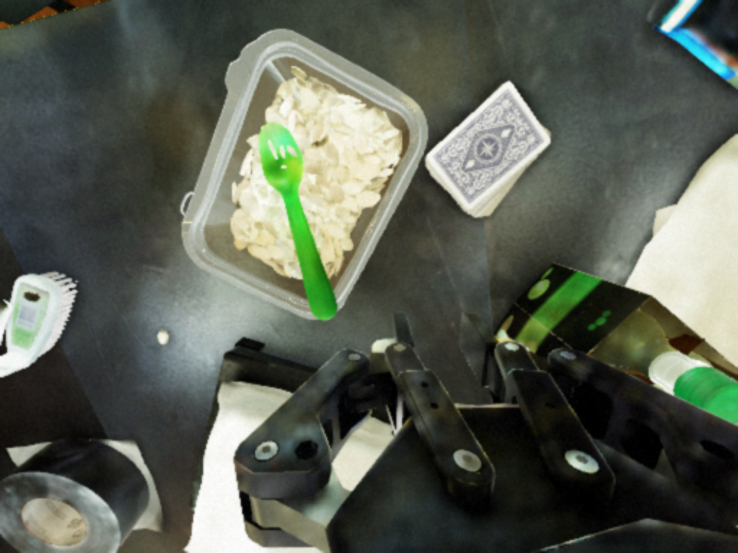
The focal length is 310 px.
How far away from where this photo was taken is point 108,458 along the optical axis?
14.54 inches

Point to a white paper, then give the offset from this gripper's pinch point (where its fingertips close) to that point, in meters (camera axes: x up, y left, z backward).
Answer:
(154, 516), offset (-0.296, 0.324, -0.244)

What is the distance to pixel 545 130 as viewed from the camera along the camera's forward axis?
27.1 cm

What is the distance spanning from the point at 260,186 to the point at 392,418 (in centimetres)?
21.4

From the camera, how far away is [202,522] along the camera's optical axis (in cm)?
29.2

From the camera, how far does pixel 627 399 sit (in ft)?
0.312

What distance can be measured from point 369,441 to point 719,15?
44.7cm

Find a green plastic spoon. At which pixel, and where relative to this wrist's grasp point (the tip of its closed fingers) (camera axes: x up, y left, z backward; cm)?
(281, 183), offset (10.2, 10.4, -7.4)

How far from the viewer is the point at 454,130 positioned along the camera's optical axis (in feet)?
0.858

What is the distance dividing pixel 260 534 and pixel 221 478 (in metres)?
0.267

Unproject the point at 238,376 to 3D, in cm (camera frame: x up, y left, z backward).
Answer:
(-10.2, 13.3, -31.2)

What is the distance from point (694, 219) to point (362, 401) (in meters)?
0.358

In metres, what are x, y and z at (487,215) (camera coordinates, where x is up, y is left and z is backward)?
(0.059, -0.114, -0.293)

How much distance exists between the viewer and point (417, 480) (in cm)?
6.9

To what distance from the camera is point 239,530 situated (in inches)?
11.33

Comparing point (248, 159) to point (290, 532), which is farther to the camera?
point (248, 159)

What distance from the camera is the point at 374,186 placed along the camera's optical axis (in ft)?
0.802

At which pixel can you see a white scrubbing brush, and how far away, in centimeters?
[42,333], 31.3 centimeters

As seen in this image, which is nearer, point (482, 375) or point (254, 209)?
point (482, 375)
